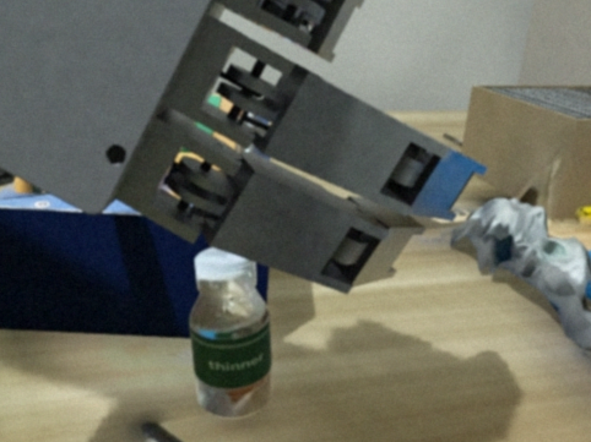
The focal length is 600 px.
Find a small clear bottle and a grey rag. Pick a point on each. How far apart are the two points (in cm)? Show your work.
Small clear bottle: at (227, 376), depth: about 29.7 cm
Grey rag: at (524, 238), depth: about 50.3 cm
Gap across the image: about 24.2 cm
Depth gap = 50.3 - 29.7 = 20.6 cm
Total distance = sqrt(gap across the image^2 + depth gap^2) = sqrt(24.2^2 + 20.6^2) = 31.8 cm
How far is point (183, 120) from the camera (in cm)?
16.6
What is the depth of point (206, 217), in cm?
16.6
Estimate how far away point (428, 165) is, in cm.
19.0
